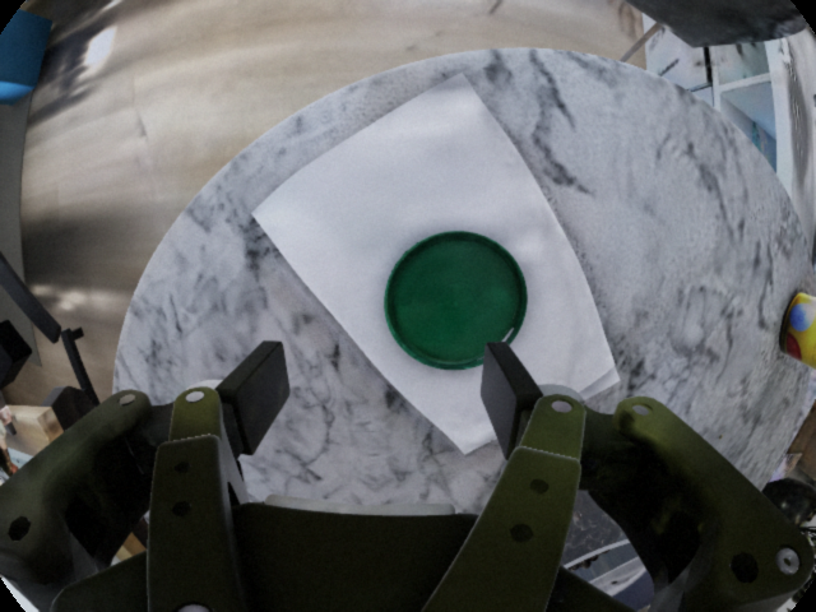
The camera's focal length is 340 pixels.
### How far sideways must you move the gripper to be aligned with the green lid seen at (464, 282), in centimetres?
right by 4.2 cm

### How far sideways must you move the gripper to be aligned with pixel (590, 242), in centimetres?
right by 12.9 cm

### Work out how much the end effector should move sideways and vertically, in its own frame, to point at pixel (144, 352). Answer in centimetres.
left by 21.0 cm / down by 4.6 cm

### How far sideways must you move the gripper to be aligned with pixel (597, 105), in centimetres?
right by 13.4 cm

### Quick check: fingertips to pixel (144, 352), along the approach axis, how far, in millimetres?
~90 mm

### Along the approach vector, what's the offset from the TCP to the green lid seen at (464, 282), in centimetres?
~8.4 cm

